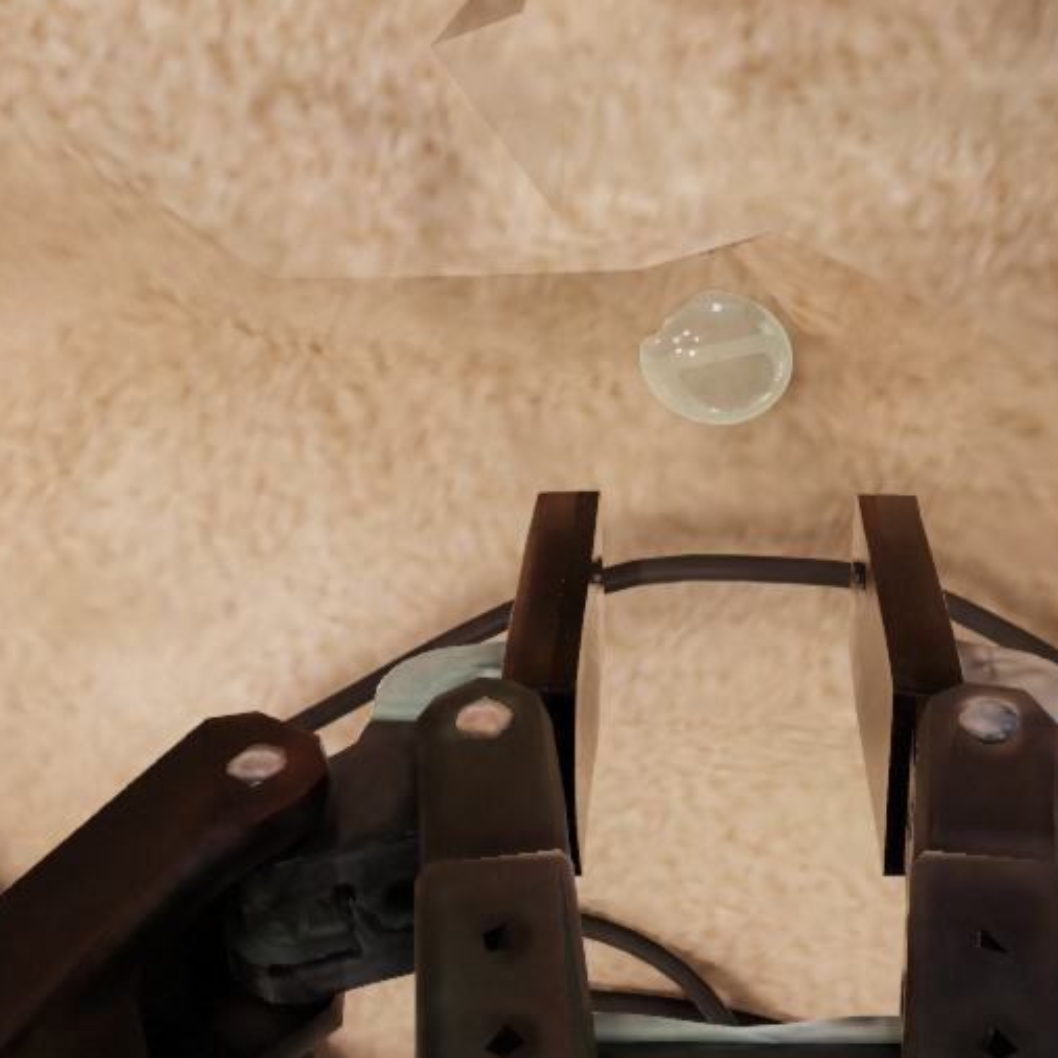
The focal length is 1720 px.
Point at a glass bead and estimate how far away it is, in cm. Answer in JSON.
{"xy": [703, 377], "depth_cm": 22.2}
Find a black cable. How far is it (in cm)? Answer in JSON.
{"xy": [655, 571], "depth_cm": 22.8}
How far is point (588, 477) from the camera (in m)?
0.24
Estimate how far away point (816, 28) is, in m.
0.21
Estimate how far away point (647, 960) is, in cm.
27.2
